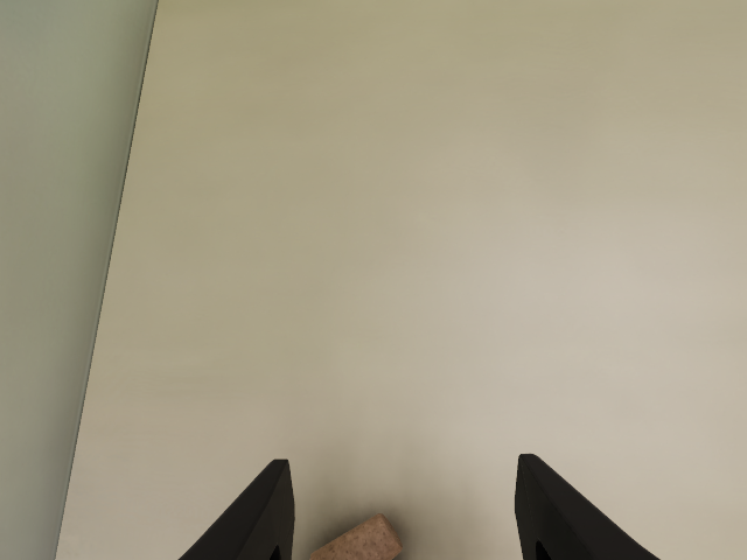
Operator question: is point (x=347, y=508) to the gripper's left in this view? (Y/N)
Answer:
Y
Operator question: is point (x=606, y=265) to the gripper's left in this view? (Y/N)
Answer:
N
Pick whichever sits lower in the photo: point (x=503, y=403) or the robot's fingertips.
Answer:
The robot's fingertips are lower in the photo.
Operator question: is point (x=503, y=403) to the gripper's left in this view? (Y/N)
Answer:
N
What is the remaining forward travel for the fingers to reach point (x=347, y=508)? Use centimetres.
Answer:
Point (x=347, y=508): 9.7 centimetres.
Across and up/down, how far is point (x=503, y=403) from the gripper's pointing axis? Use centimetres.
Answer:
It's 4.9 centimetres to the right and 6.9 centimetres down in the gripper's frame.
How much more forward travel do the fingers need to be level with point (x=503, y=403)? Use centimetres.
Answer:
Roughly 11.4 centimetres.
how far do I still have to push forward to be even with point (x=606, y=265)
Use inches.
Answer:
Approx. 5.7 inches.
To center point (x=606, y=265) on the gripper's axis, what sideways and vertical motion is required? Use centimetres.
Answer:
The sideways and vertical offset from the gripper's axis to point (x=606, y=265) is 9.4 centimetres to the right and 1.8 centimetres down.
